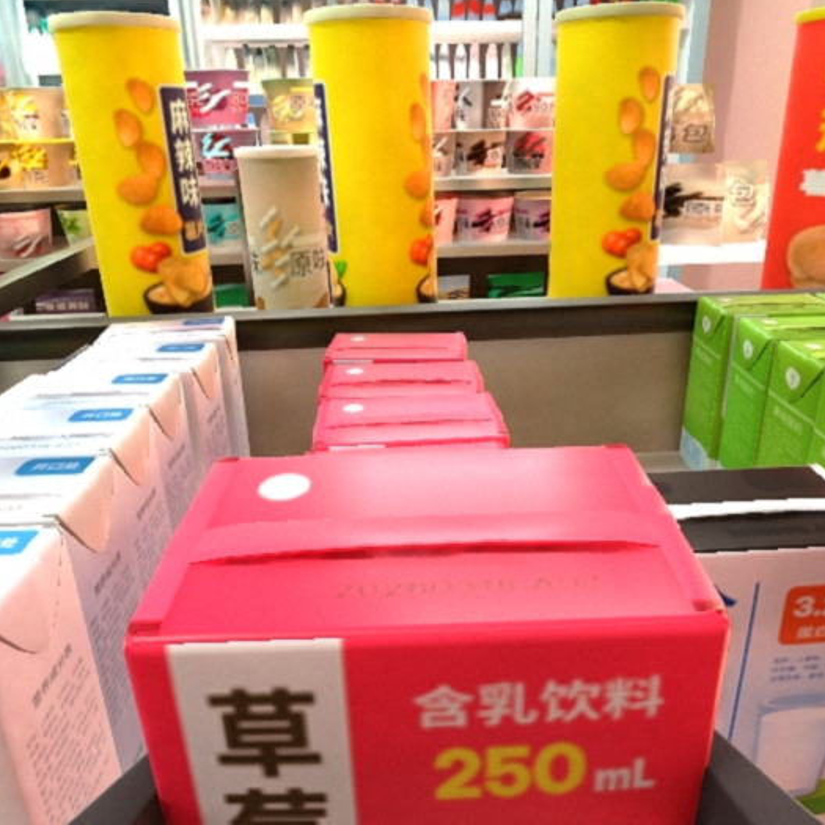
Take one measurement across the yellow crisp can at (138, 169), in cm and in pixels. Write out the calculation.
Real size ≈ 6.5 cm
Opposite edges: (81, 177), (196, 162)
Size in the image = sqrt((196 - 81)^2 + (177 - 162)^2) = 116 px
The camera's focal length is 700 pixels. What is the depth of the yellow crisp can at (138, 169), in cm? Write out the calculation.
Distance from the camera = focal length * real size / size in the image = 700 * 6.5 / 116 = 39.2 cm
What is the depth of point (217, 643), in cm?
7.1
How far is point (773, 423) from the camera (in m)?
0.322
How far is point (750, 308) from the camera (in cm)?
37.5
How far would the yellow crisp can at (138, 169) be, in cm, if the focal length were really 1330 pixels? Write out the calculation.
Distance from the camera = focal length * real size / size in the image = 1330 * 6.5 / 116 = 74.5 cm
